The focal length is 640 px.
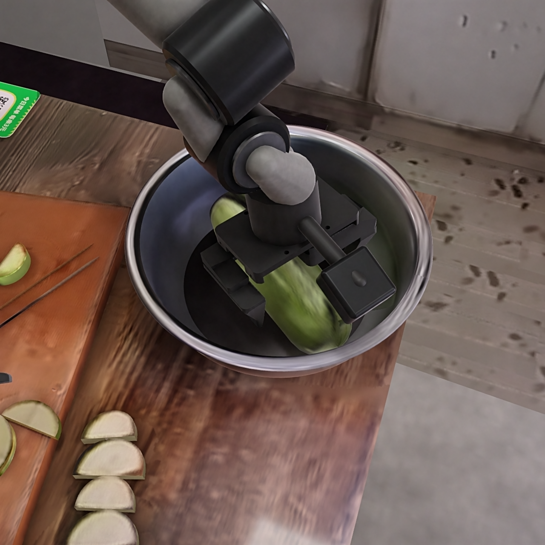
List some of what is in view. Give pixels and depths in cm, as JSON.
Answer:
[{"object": "small gourd slice", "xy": [30, 417], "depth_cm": 52.7}, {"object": "single skewer", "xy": [71, 276], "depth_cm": 61.0}]

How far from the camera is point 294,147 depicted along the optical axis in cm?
64.9

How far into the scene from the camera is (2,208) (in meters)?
0.655

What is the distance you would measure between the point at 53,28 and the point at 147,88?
32.2 centimetres

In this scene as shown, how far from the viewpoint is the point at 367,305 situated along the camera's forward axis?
0.453m

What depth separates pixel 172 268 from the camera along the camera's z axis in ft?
2.070

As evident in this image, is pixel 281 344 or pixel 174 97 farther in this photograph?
pixel 281 344

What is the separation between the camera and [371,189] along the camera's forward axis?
0.636 m

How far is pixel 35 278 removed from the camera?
610mm

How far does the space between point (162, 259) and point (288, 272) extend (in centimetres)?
13.4

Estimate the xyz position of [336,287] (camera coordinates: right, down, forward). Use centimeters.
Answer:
(4.5, 1.1, 45.4)

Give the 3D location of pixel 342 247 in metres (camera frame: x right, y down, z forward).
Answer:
(0.057, -0.021, 0.528)

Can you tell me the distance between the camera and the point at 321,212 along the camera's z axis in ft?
1.705

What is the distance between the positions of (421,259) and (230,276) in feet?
0.546

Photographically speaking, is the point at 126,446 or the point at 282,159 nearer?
the point at 282,159

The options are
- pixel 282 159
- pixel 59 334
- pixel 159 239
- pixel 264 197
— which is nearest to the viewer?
pixel 282 159

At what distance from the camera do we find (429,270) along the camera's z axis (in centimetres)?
54.8

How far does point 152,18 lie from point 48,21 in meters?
1.664
